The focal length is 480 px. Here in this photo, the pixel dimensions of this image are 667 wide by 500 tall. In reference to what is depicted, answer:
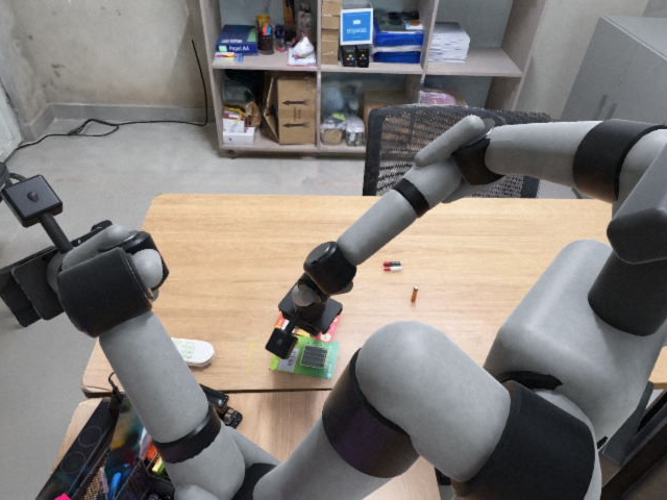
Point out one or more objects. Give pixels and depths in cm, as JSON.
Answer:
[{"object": "mesh office chair", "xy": [373, 159], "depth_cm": 140.0}]

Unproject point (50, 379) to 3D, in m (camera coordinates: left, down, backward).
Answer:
(1.000, 0.459, -1.712)

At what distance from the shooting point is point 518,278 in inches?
44.78

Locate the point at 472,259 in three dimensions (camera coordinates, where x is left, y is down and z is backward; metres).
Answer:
(-0.342, 0.024, -1.179)

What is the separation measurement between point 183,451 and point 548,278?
377mm

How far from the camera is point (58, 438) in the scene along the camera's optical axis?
1.56 metres

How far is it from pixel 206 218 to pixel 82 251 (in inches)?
31.03

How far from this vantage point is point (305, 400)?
0.87 meters

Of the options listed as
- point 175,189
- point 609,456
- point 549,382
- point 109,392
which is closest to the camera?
point 549,382

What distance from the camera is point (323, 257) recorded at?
69.4 centimetres

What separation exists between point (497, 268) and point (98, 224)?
897 millimetres

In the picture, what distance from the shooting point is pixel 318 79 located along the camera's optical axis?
259.5 centimetres

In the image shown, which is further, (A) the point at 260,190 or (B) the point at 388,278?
(A) the point at 260,190

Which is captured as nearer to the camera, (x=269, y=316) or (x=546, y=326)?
(x=546, y=326)

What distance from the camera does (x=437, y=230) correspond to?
4.129 ft

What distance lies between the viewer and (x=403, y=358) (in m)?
0.33

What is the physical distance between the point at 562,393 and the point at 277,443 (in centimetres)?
55.1

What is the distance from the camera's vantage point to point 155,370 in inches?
16.91
